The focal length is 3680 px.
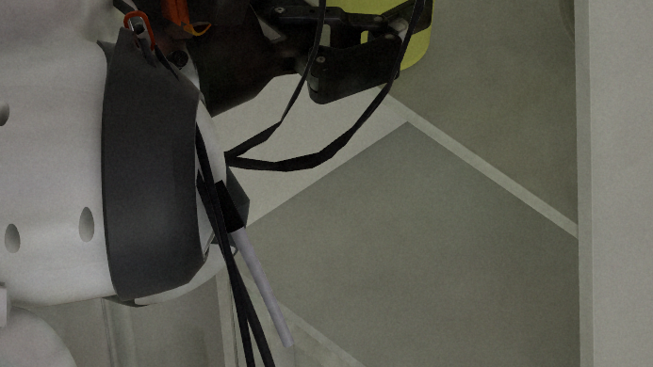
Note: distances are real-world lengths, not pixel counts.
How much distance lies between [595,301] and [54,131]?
67.3 cm

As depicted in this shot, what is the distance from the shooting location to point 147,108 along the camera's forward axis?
1572 mm

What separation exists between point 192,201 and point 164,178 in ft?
0.06

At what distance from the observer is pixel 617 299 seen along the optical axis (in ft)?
7.19

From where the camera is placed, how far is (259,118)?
8.100ft

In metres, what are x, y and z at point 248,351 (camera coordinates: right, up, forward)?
(-0.034, -0.072, 1.580)

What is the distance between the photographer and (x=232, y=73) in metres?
2.12

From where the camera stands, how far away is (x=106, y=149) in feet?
5.12

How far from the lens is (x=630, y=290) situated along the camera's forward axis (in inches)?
86.43

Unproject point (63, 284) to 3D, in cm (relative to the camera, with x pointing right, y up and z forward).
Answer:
(-11.3, -4.4, 158.4)

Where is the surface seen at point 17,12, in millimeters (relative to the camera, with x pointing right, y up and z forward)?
(-137, 76, 1635)

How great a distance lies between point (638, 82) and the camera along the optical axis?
6.845ft

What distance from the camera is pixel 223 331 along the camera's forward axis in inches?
101.53

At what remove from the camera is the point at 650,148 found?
2.13m
